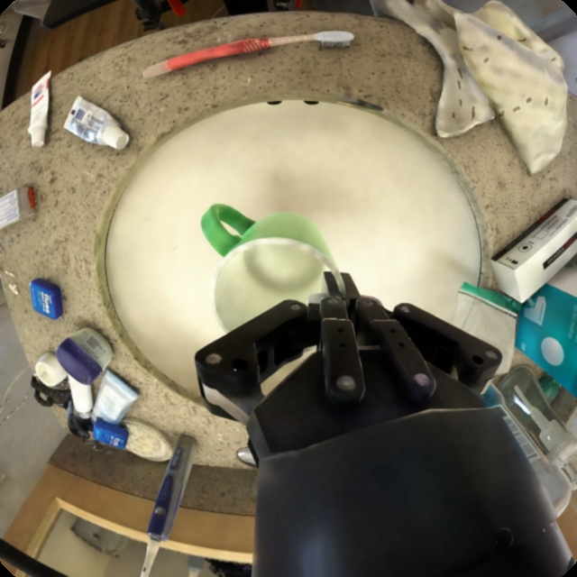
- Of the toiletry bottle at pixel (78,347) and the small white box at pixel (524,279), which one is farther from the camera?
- The toiletry bottle.
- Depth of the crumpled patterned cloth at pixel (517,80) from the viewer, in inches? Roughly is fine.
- 5 in.
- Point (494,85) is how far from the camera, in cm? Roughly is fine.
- 15 cm.
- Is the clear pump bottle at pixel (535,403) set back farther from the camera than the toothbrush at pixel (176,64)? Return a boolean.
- True
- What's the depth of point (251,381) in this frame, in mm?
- 86 mm.
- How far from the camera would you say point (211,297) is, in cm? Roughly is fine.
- 15 cm.
